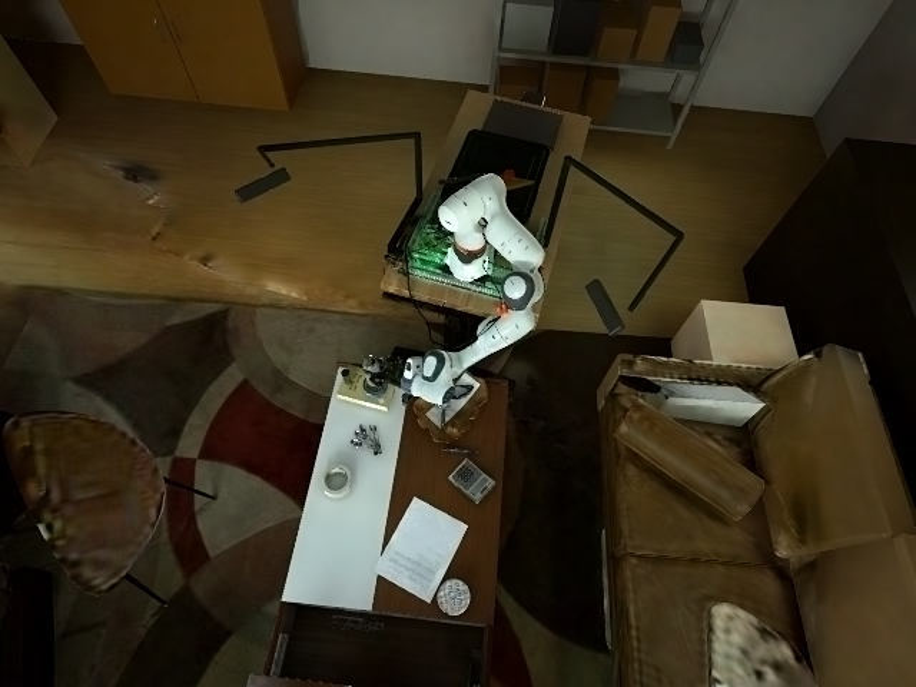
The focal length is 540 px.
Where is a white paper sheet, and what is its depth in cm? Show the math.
Position in the image: (418, 536)
Opposite edges: (401, 586), (442, 512)
Apparent size = sqrt((442 - 401)^2 + (586 - 512)^2) = 85 px
Real size: about 27.5 cm
Depth = focal length * real size / apparent size = 540 * 27.5 / 85 = 174.7 cm
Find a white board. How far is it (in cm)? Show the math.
Position in the image: (354, 537)
Opposite edges: (326, 605), (374, 408)
Apparent size = sqrt((374 - 326)^2 + (605 - 408)^2) = 203 px
Real size: about 69.6 cm
Depth = focal length * real size / apparent size = 540 * 69.6 / 203 = 185.1 cm
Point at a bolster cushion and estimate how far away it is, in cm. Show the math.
Position in the image: (686, 461)
Opposite edges: (676, 479), (703, 439)
Apparent size = sqrt((703 - 676)^2 + (479 - 439)^2) = 48 px
Real size: about 16.9 cm
Depth = focal length * real size / apparent size = 540 * 16.9 / 48 = 190.1 cm
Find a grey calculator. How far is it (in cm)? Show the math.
Position in the image: (481, 484)
Opposite edges: (457, 468), (486, 493)
Apparent size = sqrt((486 - 457)^2 + (493 - 468)^2) = 38 px
Real size: about 13.9 cm
Depth = focal length * real size / apparent size = 540 * 13.9 / 38 = 197.5 cm
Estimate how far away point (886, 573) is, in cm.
149.2
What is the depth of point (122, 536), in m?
1.734
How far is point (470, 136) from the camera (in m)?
2.181
